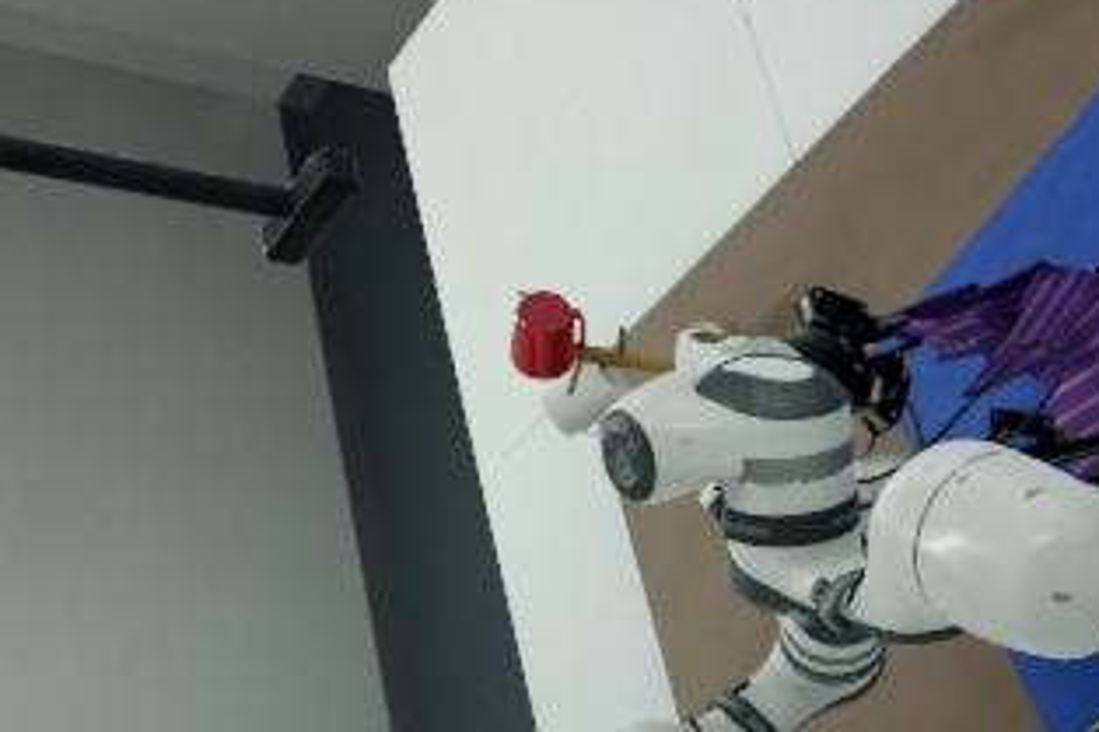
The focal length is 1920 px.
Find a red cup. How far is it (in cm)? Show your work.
Pixel: (540, 337)
Opposite edges: (547, 290), (547, 380)
Size in pixels = 380 − 290 = 90 px
Physical size ≈ 10.5 cm
Depth = focal length × physical size / size in pixels = 1920 × 10.5 / 90 = 224.0 cm
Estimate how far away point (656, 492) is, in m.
1.36
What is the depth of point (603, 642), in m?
2.57
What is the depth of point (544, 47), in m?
2.78
